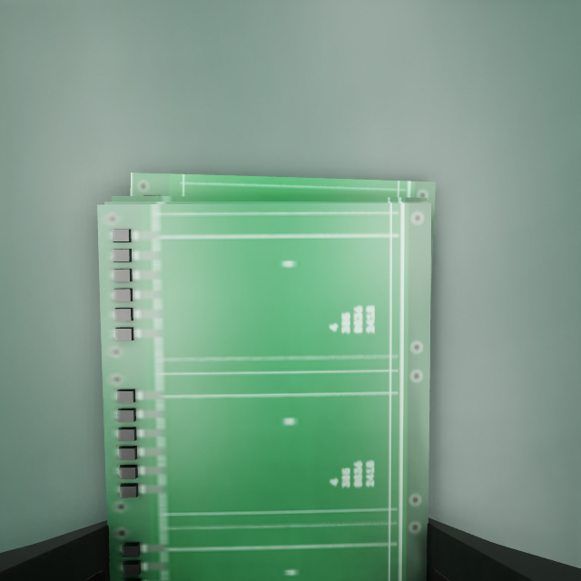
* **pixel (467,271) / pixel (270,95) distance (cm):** 7.2
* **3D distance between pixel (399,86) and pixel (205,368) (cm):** 9.0
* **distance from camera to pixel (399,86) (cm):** 12.2
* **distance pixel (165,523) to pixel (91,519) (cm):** 3.0
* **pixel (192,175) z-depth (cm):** 11.8
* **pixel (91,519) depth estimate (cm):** 12.7
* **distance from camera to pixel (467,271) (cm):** 12.5
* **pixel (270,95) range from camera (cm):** 12.1
